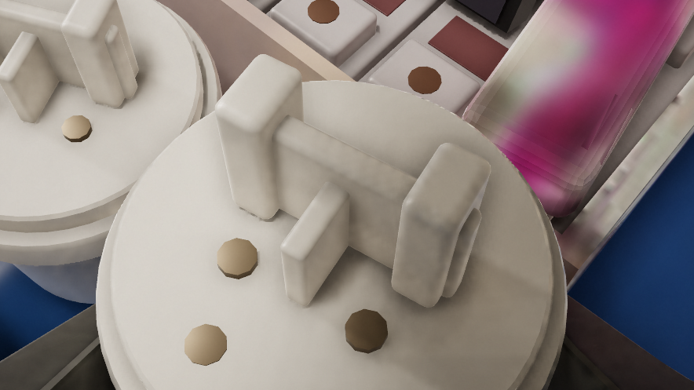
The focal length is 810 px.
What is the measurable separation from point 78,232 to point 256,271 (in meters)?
0.04

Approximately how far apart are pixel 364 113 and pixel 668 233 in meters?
0.09

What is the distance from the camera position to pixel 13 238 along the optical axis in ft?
0.37

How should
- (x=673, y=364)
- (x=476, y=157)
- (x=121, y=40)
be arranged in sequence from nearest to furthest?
(x=476, y=157), (x=121, y=40), (x=673, y=364)

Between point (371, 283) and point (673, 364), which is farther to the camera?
point (673, 364)

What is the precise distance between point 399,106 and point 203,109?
0.04m

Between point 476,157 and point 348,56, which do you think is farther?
point 348,56

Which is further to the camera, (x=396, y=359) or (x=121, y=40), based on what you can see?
(x=121, y=40)

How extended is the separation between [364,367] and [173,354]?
0.060ft

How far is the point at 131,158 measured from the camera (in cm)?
11.6

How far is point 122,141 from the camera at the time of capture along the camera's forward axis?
11.7cm

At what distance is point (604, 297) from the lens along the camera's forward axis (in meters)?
0.15

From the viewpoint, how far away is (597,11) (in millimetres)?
132

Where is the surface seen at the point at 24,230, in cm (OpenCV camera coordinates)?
(-4.5, 0.5, 11.3)

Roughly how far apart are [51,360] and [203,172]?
0.03 m

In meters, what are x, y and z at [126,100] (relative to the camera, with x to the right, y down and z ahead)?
(-0.033, -0.014, 0.121)

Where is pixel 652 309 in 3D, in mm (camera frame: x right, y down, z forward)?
(57, 21, 151)

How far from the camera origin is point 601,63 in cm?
12.7

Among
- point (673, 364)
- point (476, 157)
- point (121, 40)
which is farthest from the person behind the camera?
point (673, 364)

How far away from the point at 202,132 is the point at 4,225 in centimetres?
4.0

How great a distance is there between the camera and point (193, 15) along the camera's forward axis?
0.15 meters

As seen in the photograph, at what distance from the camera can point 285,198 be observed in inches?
3.23

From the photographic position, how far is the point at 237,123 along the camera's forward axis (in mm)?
71
